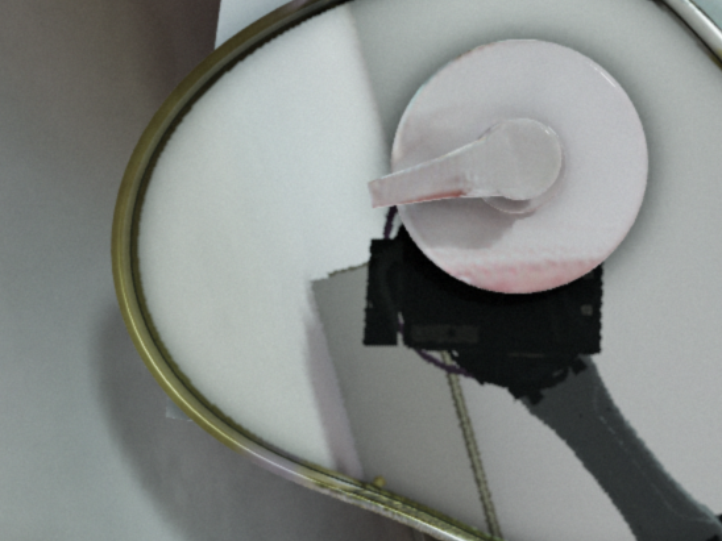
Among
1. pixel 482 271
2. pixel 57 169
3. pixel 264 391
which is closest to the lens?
pixel 482 271

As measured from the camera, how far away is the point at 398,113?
0.292 m

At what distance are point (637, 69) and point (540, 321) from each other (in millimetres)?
80

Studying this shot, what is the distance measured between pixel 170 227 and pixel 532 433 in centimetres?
13.1

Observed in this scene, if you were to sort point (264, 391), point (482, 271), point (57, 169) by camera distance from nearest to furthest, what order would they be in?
point (482, 271) < point (264, 391) < point (57, 169)

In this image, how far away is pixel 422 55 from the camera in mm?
290

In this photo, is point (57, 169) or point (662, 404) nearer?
point (662, 404)

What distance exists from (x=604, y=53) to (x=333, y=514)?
1.786ft

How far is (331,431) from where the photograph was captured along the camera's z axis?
0.979 ft

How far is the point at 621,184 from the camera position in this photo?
0.273 m

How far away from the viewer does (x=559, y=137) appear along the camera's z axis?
0.274 m

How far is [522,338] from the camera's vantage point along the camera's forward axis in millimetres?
289

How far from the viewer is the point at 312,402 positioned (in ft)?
0.980

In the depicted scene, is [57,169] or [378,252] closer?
[378,252]

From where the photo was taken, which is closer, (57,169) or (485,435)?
(485,435)

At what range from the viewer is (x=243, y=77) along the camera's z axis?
0.298 meters

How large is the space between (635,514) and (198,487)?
26.1 cm

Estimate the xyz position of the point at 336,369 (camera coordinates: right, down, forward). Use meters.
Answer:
(-0.008, 0.031, 0.297)

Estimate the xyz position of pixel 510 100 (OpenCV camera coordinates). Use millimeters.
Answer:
(43, -49, 276)

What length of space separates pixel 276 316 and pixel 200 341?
2.6 centimetres

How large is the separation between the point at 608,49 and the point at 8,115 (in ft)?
0.799

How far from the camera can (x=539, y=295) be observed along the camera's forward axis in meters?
0.288

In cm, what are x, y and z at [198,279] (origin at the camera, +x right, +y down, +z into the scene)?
(-5.2, 0.3, 30.2)
